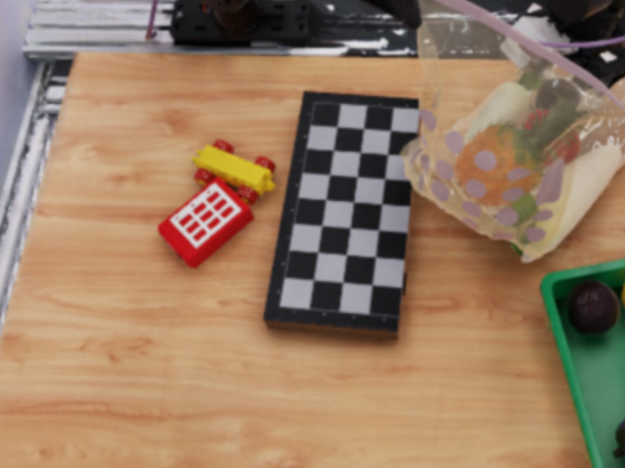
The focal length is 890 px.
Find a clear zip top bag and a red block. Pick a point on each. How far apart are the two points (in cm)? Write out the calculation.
Clear zip top bag: at (483, 80), depth ≈ 90.2 cm
Red block: at (200, 221), depth ≈ 110.4 cm
Difference in the image plane ≈ 37.1 cm
Depth difference = 110.4 - 90.2 = 20.2 cm
Straight-line distance = √(difference in the image plane² + depth difference²) = √(37.1² + 20.2²) = 42.2 cm
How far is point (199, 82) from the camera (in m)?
1.249
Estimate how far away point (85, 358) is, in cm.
105.7
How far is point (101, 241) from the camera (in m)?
1.132
